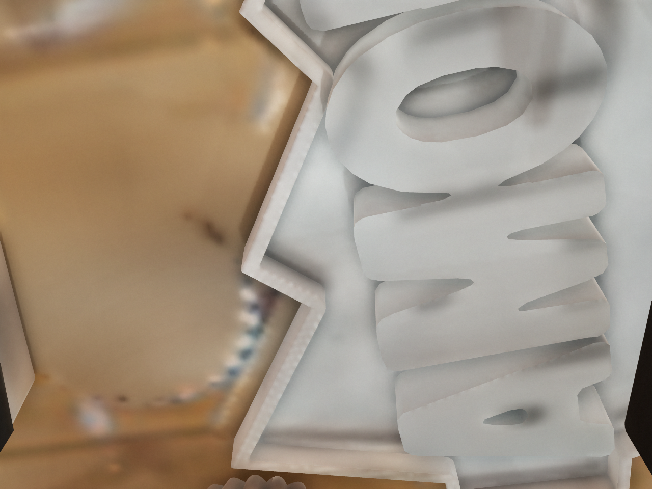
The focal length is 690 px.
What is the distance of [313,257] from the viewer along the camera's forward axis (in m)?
0.140

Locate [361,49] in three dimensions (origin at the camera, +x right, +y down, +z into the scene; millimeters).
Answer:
(6, -31, 112)

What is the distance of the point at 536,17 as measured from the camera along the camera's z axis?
0.105 metres

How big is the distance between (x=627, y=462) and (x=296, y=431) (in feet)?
0.251

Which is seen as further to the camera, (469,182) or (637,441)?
(469,182)

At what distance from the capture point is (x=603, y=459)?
0.166 m

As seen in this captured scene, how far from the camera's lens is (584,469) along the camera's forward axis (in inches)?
6.61

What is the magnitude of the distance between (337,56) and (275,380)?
69 millimetres

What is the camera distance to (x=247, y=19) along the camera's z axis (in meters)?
0.113

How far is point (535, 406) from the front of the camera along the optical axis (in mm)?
142

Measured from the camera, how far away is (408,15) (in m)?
0.114

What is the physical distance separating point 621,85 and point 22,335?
133mm

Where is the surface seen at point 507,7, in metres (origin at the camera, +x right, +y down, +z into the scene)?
(0.028, -0.036, 0.105)

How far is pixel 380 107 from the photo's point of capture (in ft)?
0.368

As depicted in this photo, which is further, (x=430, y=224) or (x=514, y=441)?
(x=514, y=441)

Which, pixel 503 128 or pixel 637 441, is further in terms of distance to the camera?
pixel 503 128
